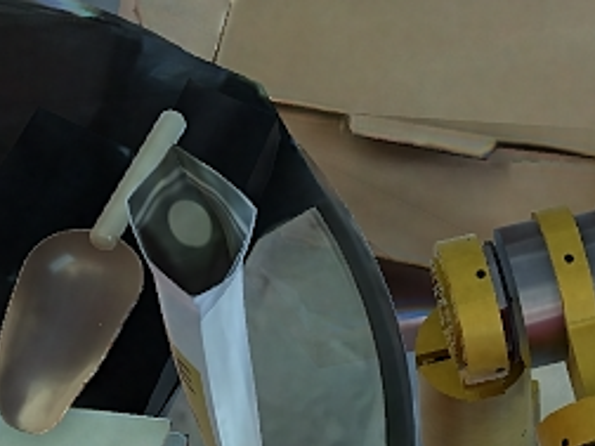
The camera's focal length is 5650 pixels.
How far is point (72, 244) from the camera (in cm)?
286.2
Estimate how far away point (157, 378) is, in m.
2.854
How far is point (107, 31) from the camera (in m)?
2.972
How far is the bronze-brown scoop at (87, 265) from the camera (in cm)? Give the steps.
Actual size ≈ 5.7 cm
Endpoints: (43, 240), (139, 294)
Size in the image = √((139 − 43)² + (294 − 240)²) = 110 px
Distance = focal length × actual size / size in the image = 5650 × 5.7 / 110 = 292.8 cm
